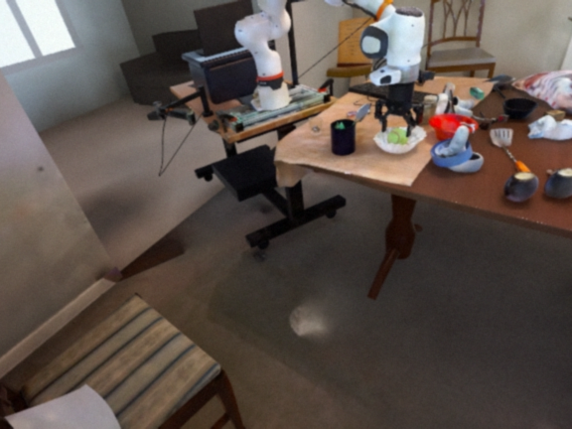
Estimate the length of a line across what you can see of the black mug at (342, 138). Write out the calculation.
Physical size ≈ 12.7 cm
Endpoints: (342, 119), (342, 155)
Apparent size = 155 − 119 = 36 px
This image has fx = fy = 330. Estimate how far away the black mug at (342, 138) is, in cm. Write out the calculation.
Depth = focal length × physical size ÷ apparent size = 330 × 12.7 ÷ 36 = 116.4 cm
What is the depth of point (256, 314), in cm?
161.6
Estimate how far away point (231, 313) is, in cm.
164.5
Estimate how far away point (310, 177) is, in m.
2.572
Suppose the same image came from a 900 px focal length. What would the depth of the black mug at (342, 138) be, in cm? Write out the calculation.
Depth = focal length × physical size ÷ apparent size = 900 × 12.7 ÷ 36 = 317.5 cm
